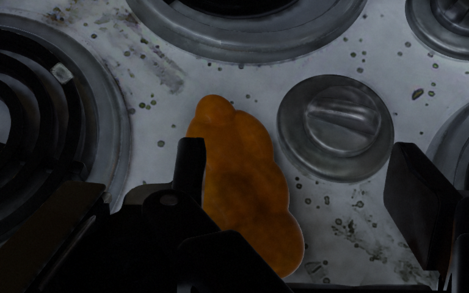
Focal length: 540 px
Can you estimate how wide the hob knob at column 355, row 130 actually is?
Approx. 3.4 cm.
